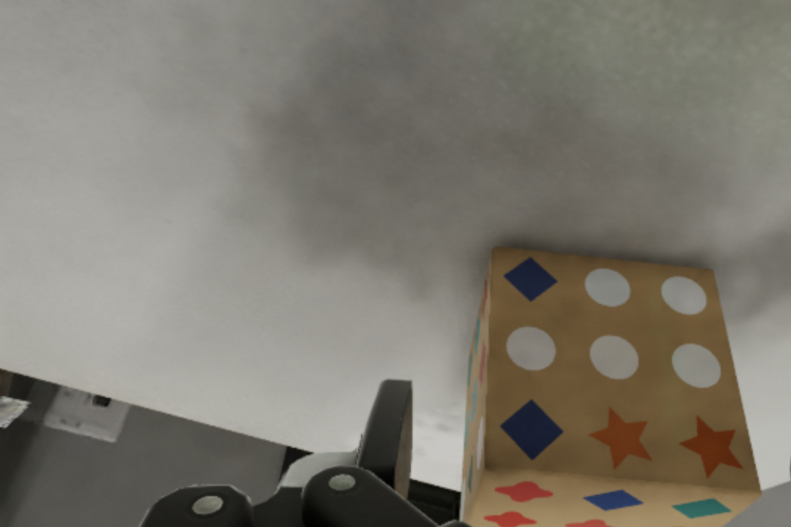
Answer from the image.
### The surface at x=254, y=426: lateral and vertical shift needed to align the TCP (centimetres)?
11.3 cm left; 5.8 cm down

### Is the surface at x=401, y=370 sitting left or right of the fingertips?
Left

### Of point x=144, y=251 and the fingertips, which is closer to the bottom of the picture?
The fingertips

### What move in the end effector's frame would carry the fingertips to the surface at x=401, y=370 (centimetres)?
5.2 cm left; 2.0 cm down; 6.2 cm forward

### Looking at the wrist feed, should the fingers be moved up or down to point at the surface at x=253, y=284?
Up

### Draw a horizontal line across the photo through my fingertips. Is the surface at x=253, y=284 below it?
No

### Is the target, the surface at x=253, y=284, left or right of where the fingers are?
Left

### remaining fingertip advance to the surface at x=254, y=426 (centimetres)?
9.4 cm

